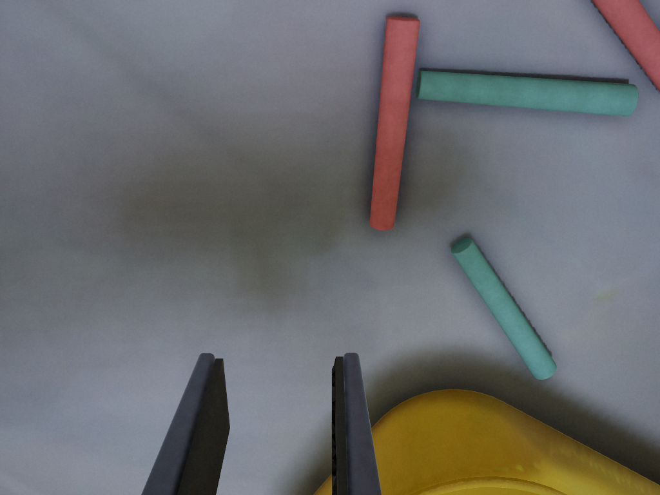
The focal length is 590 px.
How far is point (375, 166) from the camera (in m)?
0.209
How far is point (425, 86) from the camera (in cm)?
19.3
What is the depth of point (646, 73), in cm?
19.7
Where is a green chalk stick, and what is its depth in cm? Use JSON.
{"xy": [532, 95], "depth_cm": 19.4}
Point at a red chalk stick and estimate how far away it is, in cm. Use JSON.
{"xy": [394, 135], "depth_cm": 20.0}
